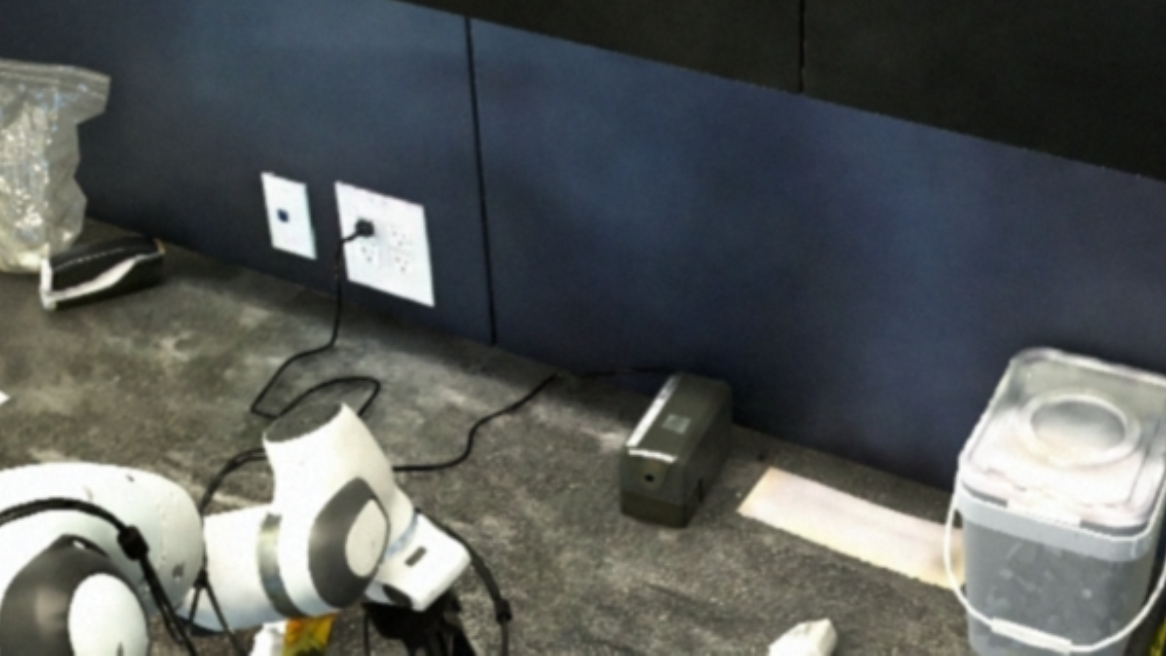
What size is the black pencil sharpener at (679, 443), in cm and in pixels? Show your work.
True span ≈ 18.1 cm
Endpoints: (635, 517), (718, 380)
Span in the image = sqrt((718 - 635)^2 + (517 - 380)^2) = 160 px
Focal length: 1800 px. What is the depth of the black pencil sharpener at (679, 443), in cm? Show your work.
Distance = focal length * true span / span in the image = 1800 * 18.1 / 160 = 203.6 cm
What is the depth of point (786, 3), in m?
1.464
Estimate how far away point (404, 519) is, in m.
1.560
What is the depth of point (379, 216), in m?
2.277
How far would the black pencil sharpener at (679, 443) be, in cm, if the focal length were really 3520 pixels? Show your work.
Distance = focal length * true span / span in the image = 3520 * 18.1 / 160 = 398.2 cm
